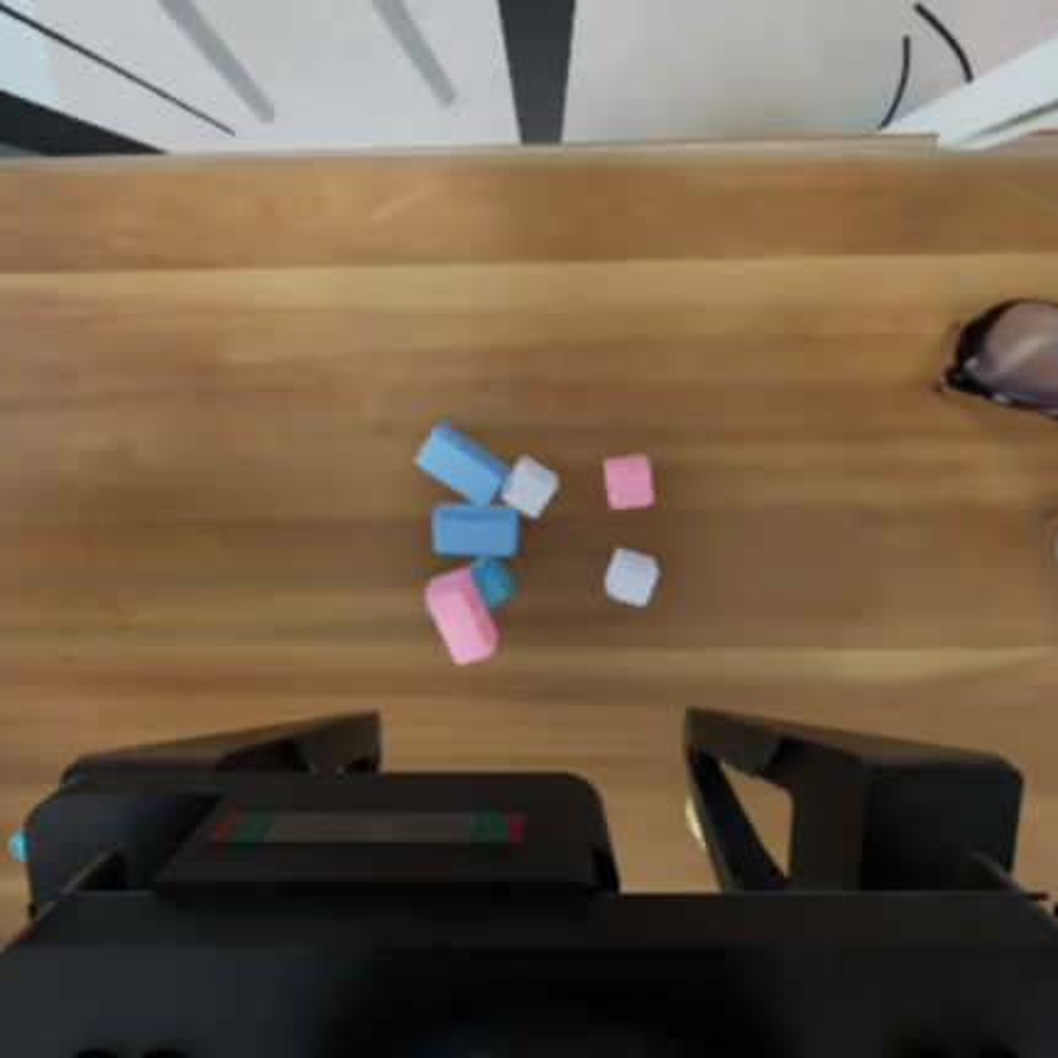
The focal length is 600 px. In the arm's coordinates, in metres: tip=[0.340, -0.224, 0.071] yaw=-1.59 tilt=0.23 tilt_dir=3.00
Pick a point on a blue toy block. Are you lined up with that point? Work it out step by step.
Blue toy block: at (500, 532)
Spot straight below the gripper: (540, 523)
Gap right in the image ≈ -0.018 m
Gap up in the image ≈ 0.004 m
Image right, in the arm's axes = (cos(yaw), sin(yaw)) = (cos(-1.59), sin(-1.59)) = (-0.019, -1.000)
Image up, in the arm's axes = (-sin(yaw), cos(yaw)) = (1.000, -0.019)
Move = gap right × image right + gap up × image up = -0.018 × (-0.019, -1.000) + 0.004 × (1.000, -0.019) = (0.004, 0.018) m
Target = tip + move = (0.340, -0.224) + (0.004, 0.018) = (0.344, -0.206) m
Length of the move = √(0.004² + 0.018²) = 0.018 m
Lined up (within 0.02 m)? 0.018 < 0.02, so yes
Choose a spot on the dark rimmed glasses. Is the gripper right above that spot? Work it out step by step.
Dark rimmed glasses: at (1010, 353)
Spot straight below the gripper: (540, 523)
Gap right in the image ≈ 0.199 m
Gap up in the image ≈ 0.084 m
Image right, in the arm's axes = (cos(yaw), sin(yaw)) = (cos(-1.59), sin(-1.59)) = (-0.019, -1.000)
Image up, in the arm's axes = (-sin(yaw), cos(yaw)) = (1.000, -0.019)
Move = gap right × image right + gap up × image up = 0.199 × (-0.019, -1.000) + 0.084 × (1.000, -0.019) = (0.080, -0.201) m
Target = tip + move = (0.340, -0.224) + (0.080, -0.201) = (0.420, -0.425) m
Length of the move = √(0.080² + (-0.201)²) = 0.216 m
Lined up (within 0.02 m)? 0.216 ≥ 0.02, so no
